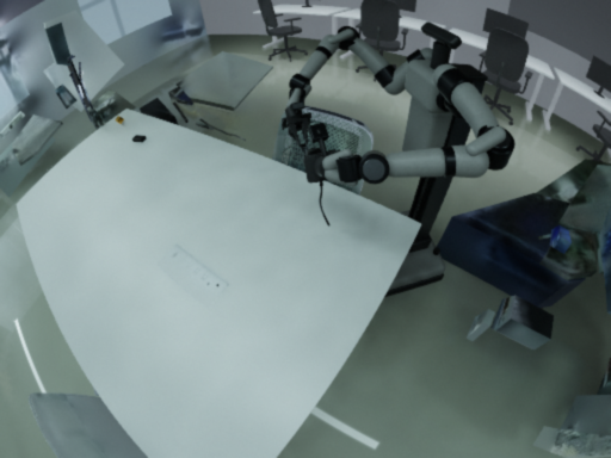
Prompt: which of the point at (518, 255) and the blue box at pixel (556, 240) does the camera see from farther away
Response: It would be the point at (518, 255).

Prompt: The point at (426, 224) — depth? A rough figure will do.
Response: Approximately 55 inches.

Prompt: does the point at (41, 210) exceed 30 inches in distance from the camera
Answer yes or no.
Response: Yes

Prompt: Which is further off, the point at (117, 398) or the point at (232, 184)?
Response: That would be the point at (232, 184).

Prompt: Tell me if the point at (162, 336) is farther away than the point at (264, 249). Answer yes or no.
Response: No

